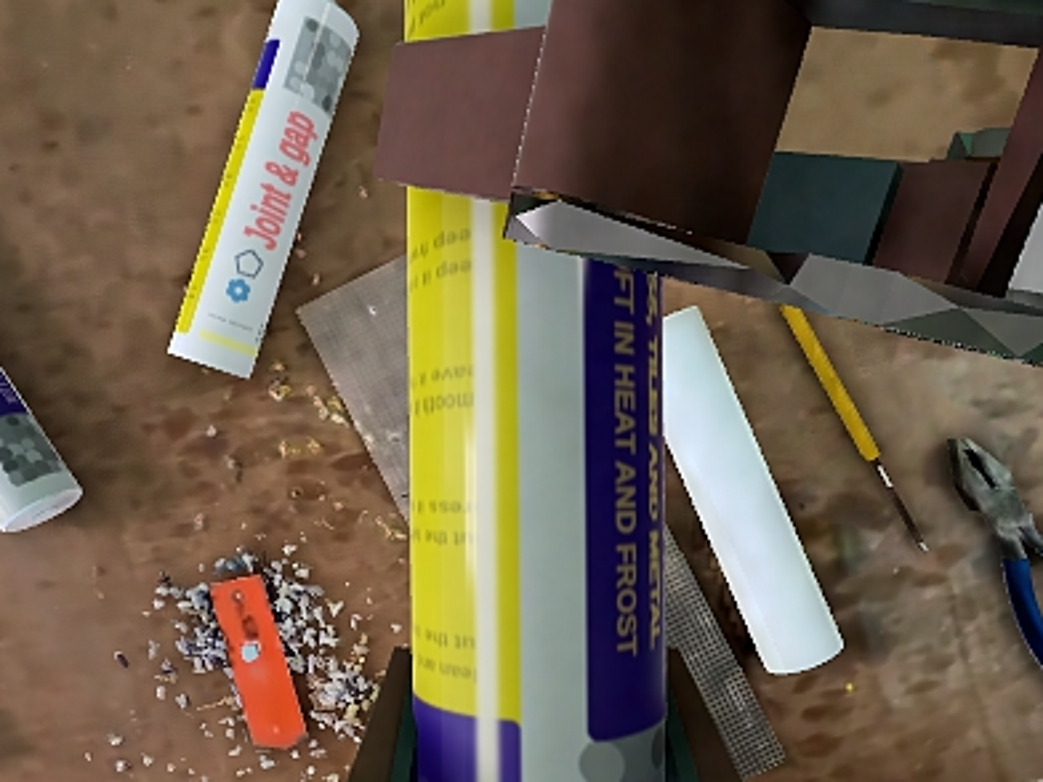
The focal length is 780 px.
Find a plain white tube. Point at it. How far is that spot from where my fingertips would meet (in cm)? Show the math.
Where the fingertips would meet: at (536, 689), depth ~ 16.4 cm
Plain white tube: at (780, 623), depth ~ 44.5 cm
Forward = object depth - fingertip depth = 44.5 - 16.4 = 28.1 cm
Right of the fingertips ~ 15.1 cm
Down from the fingertips ~ 3.5 cm
Distance = sqrt(forward**2 + right**2 + down**2) = sqrt(28.1**2 + 15.1**2 + 3.5**2) = 32.1 cm
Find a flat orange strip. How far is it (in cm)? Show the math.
Location: (240, 621)
Edge pixels: (234, 580), (283, 749)
Size in pixels = sqrt((283 - 234)**2 + (749 - 580)**2) = 176 px
Real size ~ 11.1 cm
Depth = focal length * real size / size in pixels = 780 * 11.1 / 176 = 49.2 cm
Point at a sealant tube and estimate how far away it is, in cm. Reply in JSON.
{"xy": [286, 168], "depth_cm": 44.3}
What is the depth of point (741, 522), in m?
0.443
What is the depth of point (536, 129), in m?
0.067
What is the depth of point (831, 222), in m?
0.130
